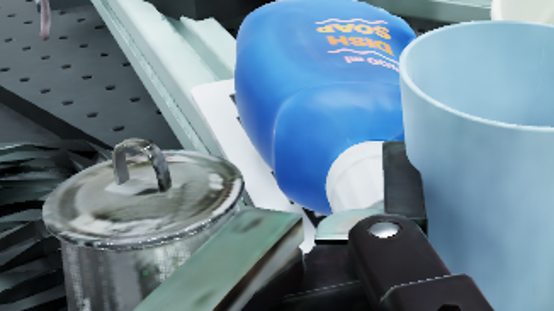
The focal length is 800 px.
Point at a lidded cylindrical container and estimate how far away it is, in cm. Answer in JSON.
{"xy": [167, 191], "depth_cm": 22.7}
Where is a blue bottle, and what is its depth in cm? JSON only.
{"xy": [330, 48], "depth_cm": 25.4}
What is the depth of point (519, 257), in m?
0.149
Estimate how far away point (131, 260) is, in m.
0.212
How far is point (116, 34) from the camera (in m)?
0.500
